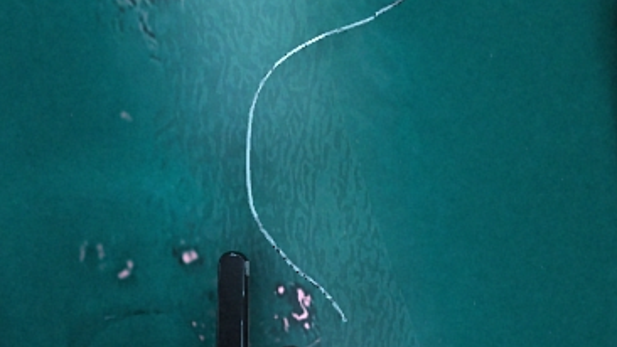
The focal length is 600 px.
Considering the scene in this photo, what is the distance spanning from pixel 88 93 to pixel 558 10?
9.2cm

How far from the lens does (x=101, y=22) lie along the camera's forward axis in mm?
113

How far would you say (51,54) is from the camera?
4.38 inches

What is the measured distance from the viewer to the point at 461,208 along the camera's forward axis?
127mm

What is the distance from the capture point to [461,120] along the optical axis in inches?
4.94

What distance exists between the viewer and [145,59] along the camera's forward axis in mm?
114

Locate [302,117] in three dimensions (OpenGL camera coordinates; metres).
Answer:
(-0.002, 0.011, -0.120)

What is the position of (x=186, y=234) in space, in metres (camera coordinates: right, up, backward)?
(-0.025, -0.012, -0.118)

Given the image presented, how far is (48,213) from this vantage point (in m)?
0.11

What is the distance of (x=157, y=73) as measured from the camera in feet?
0.38

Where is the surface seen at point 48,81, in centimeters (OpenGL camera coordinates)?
(-5.1, 1.8, -11.2)

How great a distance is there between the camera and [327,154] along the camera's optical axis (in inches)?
4.79

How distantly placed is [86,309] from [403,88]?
77mm

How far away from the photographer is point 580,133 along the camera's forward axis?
0.425ft
